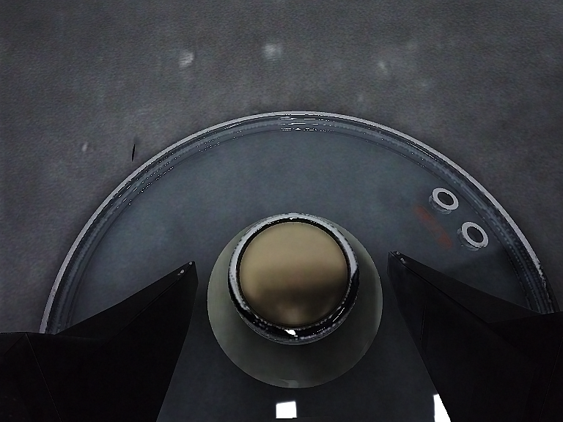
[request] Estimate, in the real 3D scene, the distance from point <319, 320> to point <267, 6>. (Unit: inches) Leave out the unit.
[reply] 10
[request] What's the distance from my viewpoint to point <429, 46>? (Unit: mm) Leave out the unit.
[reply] 254
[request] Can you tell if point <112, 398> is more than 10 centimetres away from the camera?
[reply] no
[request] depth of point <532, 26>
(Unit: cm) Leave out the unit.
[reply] 26
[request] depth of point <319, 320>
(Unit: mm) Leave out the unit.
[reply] 110
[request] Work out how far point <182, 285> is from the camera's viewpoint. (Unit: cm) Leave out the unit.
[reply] 12
